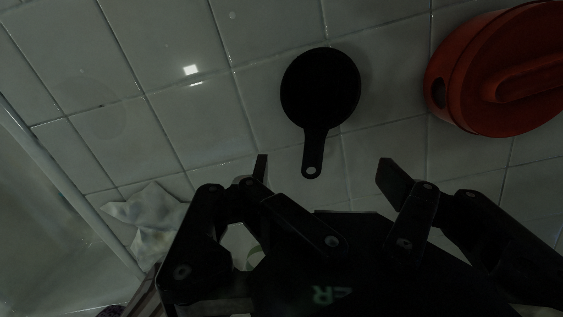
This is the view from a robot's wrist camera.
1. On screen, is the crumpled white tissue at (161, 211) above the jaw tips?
no
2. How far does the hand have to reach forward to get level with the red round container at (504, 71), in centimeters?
5.5
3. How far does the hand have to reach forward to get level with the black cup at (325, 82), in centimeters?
11.5
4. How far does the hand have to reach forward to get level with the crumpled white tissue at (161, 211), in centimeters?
10.6
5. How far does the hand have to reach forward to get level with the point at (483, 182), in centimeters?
11.8
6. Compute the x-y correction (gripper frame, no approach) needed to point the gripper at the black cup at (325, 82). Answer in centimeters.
right: 2.1, up: 4.6
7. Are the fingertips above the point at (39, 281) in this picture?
yes
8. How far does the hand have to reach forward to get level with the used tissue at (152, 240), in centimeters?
9.5
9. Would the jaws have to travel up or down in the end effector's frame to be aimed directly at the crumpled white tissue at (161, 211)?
down
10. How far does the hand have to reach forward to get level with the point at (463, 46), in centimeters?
7.7
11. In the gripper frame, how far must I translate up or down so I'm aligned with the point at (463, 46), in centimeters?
up: 8.3
